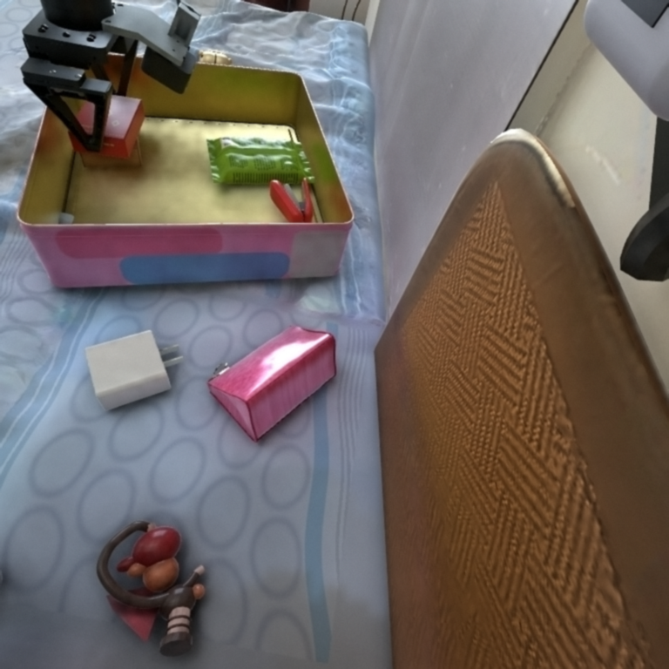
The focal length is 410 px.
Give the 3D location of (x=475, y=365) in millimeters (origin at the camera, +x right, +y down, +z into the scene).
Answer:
(70, 15, 206)

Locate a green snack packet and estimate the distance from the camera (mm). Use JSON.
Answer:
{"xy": [253, 155], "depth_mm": 484}

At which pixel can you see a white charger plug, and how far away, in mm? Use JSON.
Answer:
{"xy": [119, 358], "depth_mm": 320}

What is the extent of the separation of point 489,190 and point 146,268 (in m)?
0.29

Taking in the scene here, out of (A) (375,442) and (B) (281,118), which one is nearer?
(A) (375,442)

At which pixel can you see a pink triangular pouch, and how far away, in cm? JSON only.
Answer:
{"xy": [282, 386], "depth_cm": 31.5}

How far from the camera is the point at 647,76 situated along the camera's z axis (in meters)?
0.07

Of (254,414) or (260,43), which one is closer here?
(254,414)

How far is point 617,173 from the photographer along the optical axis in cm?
17.0

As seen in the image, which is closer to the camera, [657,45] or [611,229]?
[657,45]

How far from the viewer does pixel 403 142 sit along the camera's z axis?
1.606 feet

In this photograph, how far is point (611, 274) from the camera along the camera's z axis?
13.9 centimetres

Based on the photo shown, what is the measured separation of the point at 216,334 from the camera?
14.97 inches

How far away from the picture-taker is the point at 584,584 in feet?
0.41

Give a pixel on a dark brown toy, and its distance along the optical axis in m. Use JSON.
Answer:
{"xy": [144, 604], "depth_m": 0.239}

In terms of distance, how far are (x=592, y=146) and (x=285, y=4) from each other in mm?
1091

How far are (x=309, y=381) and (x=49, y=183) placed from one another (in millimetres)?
307

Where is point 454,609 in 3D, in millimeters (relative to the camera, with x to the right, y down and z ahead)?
(57, 131, 197)

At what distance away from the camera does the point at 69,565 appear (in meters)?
0.26

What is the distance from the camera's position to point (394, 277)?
45.4 cm

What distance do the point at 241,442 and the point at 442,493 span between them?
6.56 inches

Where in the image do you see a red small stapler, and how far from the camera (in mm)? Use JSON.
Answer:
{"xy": [283, 192], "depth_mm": 459}
